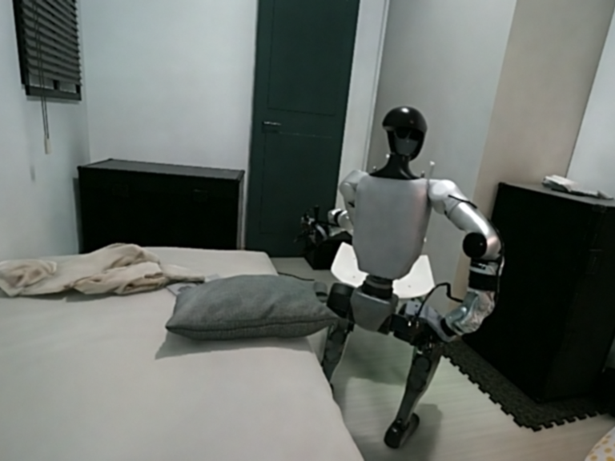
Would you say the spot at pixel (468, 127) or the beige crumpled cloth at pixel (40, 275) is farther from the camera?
spot at pixel (468, 127)

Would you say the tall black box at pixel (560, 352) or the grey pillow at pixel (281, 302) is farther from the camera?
tall black box

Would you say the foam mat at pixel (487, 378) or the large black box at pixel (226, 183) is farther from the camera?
large black box

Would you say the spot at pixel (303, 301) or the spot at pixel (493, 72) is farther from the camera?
spot at pixel (493, 72)

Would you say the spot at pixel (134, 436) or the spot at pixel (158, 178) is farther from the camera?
spot at pixel (158, 178)

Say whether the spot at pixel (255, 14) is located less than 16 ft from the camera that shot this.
yes

